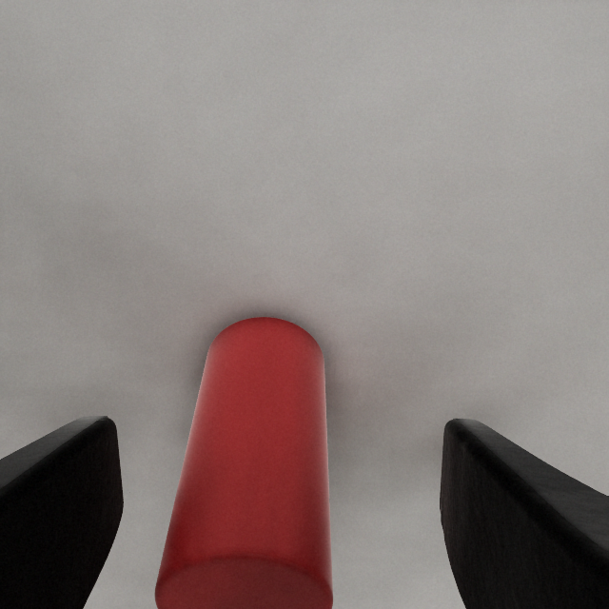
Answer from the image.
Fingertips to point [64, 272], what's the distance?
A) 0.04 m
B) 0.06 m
B
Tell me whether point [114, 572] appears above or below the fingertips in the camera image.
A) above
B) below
B
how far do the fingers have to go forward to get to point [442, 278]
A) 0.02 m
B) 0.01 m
A
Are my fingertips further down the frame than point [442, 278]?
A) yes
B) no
A
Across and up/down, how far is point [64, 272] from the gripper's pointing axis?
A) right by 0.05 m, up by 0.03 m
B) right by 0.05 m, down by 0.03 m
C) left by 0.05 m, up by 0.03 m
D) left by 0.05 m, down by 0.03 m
C
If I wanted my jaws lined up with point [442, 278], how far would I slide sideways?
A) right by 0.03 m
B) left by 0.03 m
A
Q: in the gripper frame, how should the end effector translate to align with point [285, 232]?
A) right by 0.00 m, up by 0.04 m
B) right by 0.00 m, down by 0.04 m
A
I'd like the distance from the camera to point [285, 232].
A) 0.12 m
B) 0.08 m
A
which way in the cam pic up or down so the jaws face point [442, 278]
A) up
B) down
A
